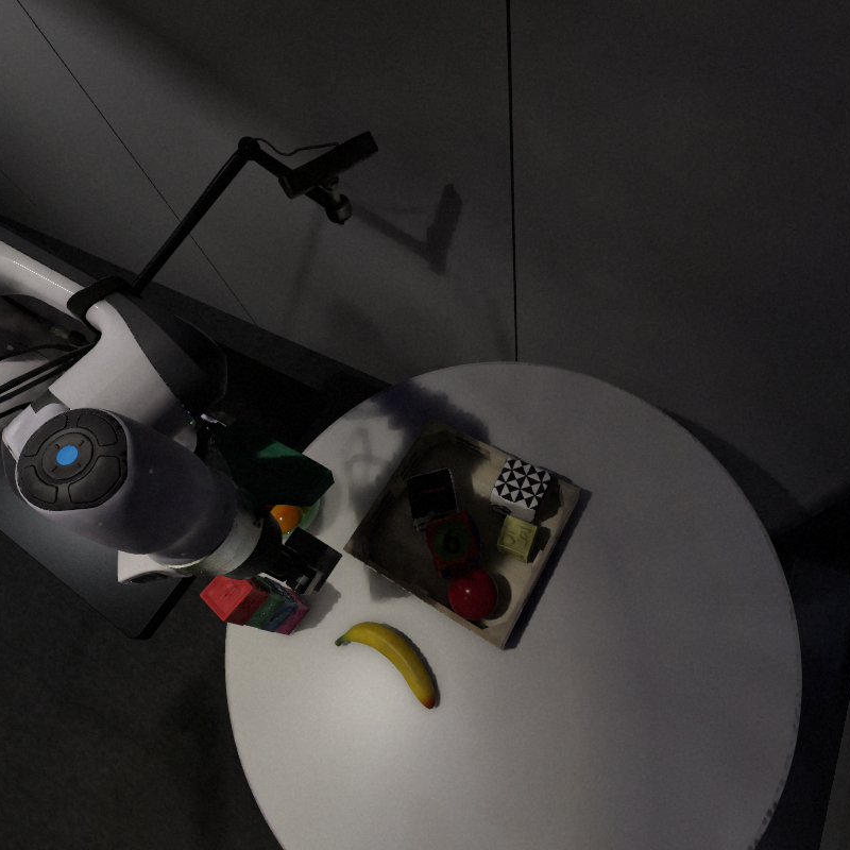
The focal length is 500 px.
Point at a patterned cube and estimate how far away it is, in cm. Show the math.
Pixel: (533, 489)
Edges: (496, 480), (545, 501)
Apparent size = √((545 − 496)² + (501 − 480)²) = 53 px
Actual size ≈ 8.7 cm
Distance from the camera = focal length × actual size ÷ apparent size = 500 × 8.7 ÷ 53 = 82.1 cm
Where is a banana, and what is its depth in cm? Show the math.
Pixel: (421, 686)
Edges: (350, 627), (432, 684)
Apparent size = √((432 − 350)² + (684 − 627)²) = 100 px
Actual size ≈ 15.5 cm
Distance from the camera = focal length × actual size ÷ apparent size = 500 × 15.5 ÷ 100 = 77.5 cm
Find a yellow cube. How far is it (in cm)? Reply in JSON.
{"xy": [515, 529], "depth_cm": 80.6}
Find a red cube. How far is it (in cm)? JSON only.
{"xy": [242, 605], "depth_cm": 65.6}
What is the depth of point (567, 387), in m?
0.980
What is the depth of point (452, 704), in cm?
74.9
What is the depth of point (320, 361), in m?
2.453
